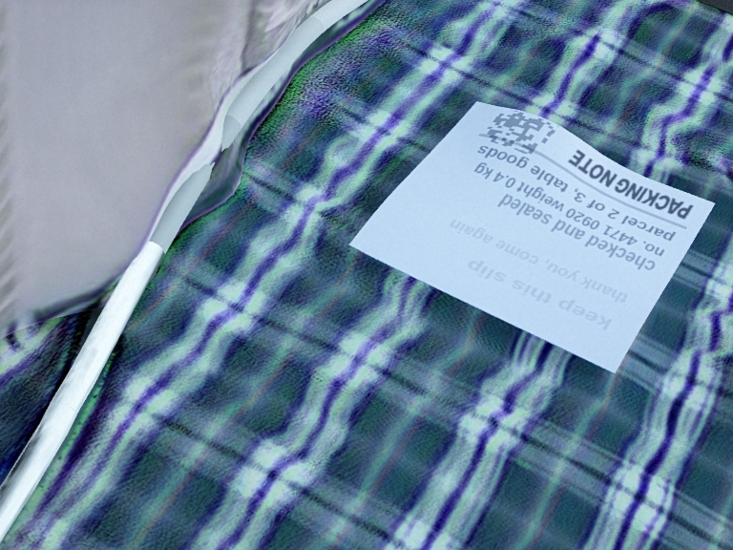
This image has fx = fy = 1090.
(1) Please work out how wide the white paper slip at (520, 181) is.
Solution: Around 8.0 centimeters, I'd say.
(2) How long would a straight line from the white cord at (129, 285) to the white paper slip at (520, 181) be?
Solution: That's roughly 11.5 centimeters.
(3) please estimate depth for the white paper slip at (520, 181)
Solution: 32.0 centimeters or so.
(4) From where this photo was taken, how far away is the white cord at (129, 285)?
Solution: Roughly 27.5 centimeters from the viewpoint.
